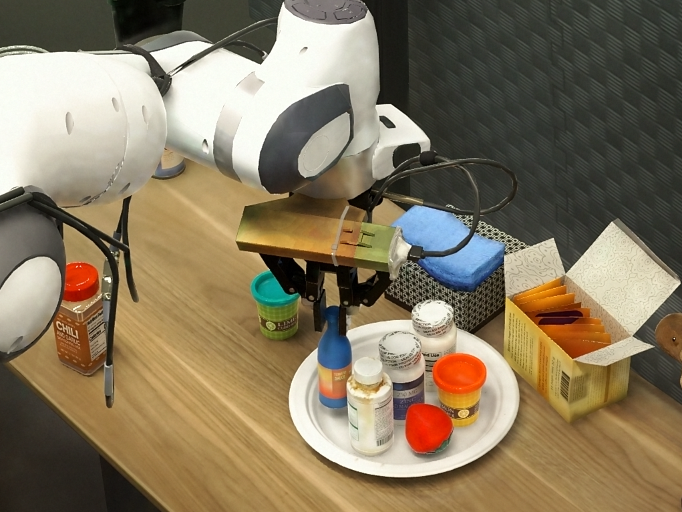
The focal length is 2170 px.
From the camera's viewpoint, is point (82, 157) closer in than point (439, 247)? Reply YES or NO. YES
Point (13, 343): less than 0.9m from camera? Reply YES or NO. NO
What's the length of the vector from the teal lidded tub at (286, 317) to the yellow open box at (601, 286) (m)? Reply in plain English. ~0.31m
What's the camera's distance to the supplement bottle at (375, 405) (m)? Reply in plain English. Close to 1.98m.
Is the teal lidded tub at (286, 317) more than 1.5m from where the picture was taken? Reply YES or NO. YES
For this image, determine the depth of the yellow open box at (601, 286). [m] Reply in plain English. About 2.07m from the camera.
Could you estimate how far point (637, 323) is from the camera (m)? Reply in plain English. 2.03m, roughly.
Measure how far the supplement bottle at (375, 405) and point (439, 247) are from each other. [m] Reply in plain English. About 0.22m apart.
